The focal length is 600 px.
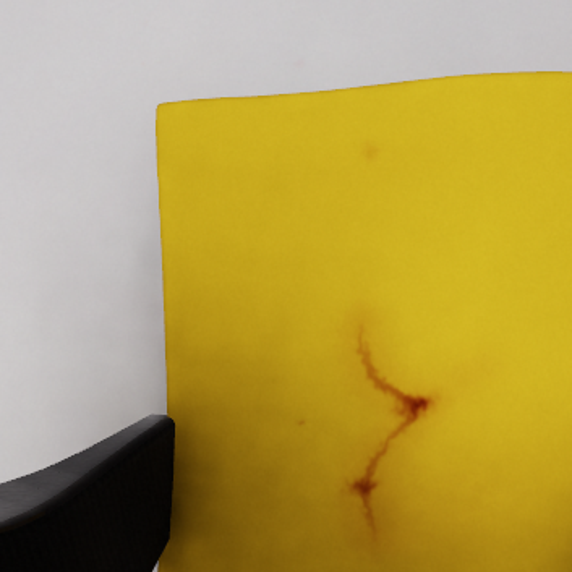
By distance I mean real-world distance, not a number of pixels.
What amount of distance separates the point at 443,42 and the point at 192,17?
11.0 cm

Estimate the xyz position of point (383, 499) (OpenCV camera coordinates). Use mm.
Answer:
(18, 41, 109)

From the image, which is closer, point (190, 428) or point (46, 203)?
point (190, 428)

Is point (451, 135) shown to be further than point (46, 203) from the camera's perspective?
No

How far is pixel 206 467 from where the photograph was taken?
0.389ft

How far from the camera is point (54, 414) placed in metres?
0.23

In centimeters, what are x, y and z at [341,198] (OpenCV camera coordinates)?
(1.1, -1.8, 12.2)

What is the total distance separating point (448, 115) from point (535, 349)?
0.05 m

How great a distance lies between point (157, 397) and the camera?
8.53 inches

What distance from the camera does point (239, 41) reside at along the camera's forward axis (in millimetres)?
238

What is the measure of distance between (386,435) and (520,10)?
0.19m

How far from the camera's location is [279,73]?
0.755ft

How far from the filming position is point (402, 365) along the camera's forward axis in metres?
0.11

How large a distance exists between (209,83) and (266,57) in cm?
2.5

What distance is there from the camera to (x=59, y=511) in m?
0.08

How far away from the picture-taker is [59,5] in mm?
269

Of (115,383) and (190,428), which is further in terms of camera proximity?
(115,383)
